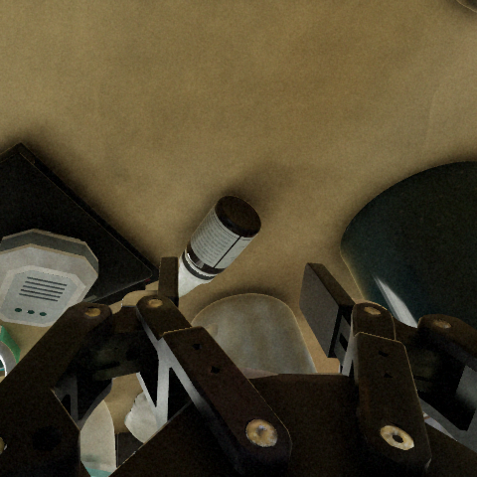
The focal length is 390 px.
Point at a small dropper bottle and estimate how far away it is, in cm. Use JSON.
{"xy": [202, 247], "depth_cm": 20.1}
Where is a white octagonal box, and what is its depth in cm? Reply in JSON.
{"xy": [45, 286], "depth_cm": 18.1}
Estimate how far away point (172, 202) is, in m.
0.20
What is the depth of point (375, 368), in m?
0.09
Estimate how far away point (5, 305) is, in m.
0.19
